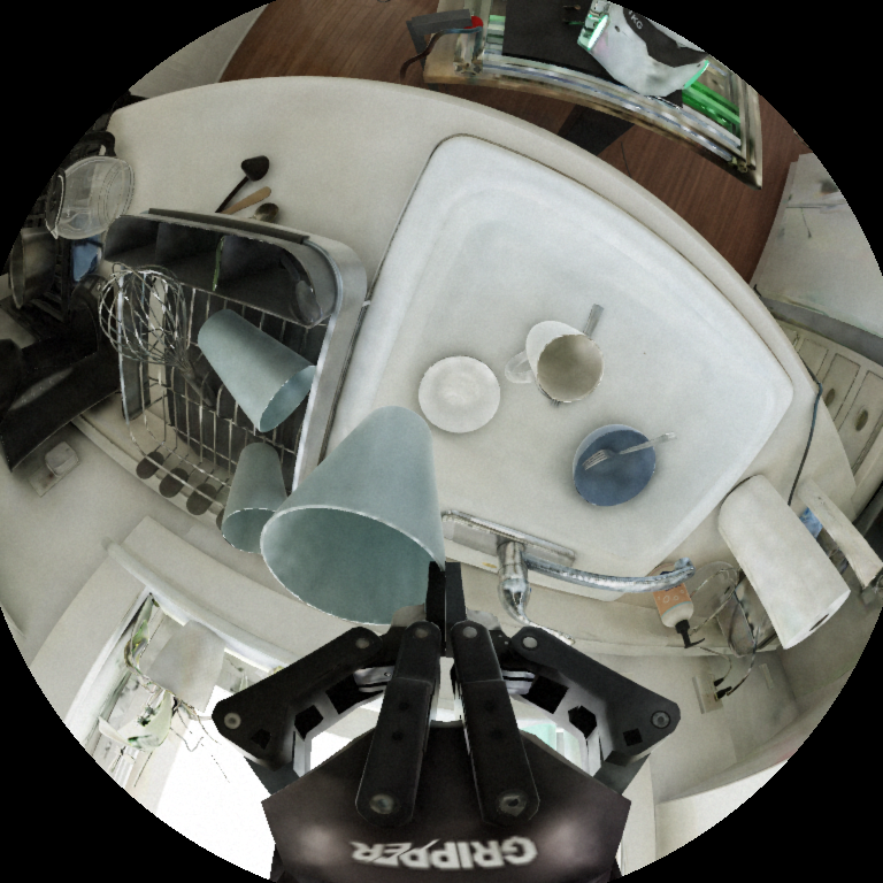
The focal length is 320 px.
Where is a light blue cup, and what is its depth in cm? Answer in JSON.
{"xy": [242, 363], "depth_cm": 26.2}
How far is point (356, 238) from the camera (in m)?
0.303
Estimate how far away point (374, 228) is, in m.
0.296
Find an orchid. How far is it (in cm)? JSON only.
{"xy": [193, 678], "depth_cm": 22.5}
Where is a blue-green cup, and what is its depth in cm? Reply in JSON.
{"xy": [337, 516], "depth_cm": 19.7}
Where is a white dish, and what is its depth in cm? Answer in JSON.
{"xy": [458, 388], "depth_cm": 56.5}
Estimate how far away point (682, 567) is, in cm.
30.1
